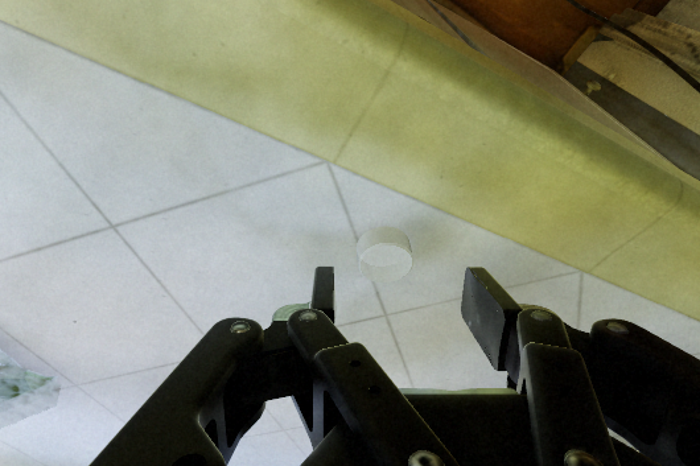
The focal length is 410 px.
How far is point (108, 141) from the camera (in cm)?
17.1
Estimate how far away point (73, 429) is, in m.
0.319
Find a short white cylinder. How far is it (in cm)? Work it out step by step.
Position in the image: (378, 262)
Edges: (385, 226), (385, 282)
Size in the image = 282 - 226 = 56 px
Real size ~ 2.8 cm
Distance = focal length * real size / size in the image = 410 * 2.8 / 56 = 20.5 cm
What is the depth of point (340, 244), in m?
0.208
